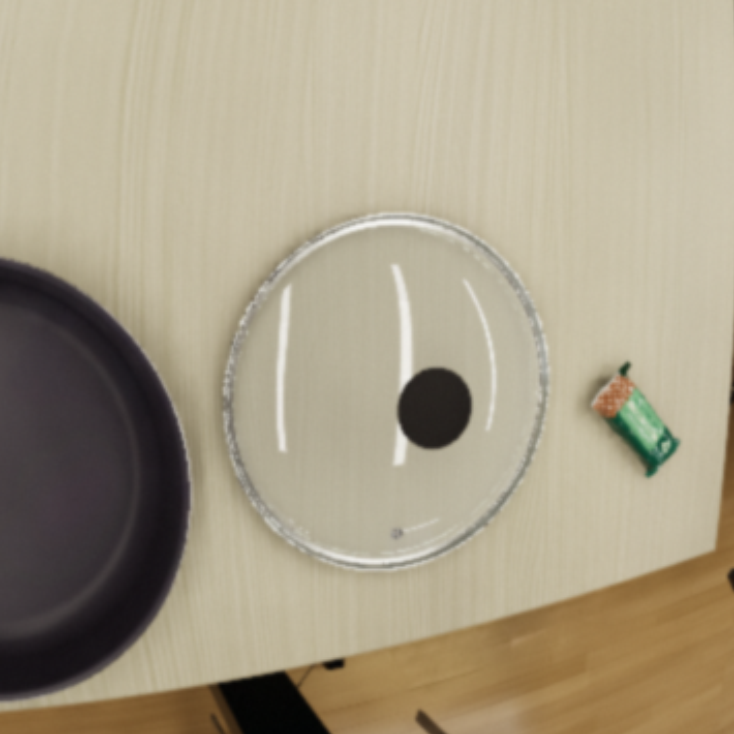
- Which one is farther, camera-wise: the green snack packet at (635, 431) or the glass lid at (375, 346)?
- the green snack packet
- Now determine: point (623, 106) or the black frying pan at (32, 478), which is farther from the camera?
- point (623, 106)
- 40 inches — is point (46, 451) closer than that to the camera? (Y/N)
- Y
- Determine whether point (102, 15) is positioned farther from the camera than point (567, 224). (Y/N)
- N
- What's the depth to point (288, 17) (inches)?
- around 18.6 inches
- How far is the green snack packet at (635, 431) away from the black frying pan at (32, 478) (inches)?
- around 20.2 inches
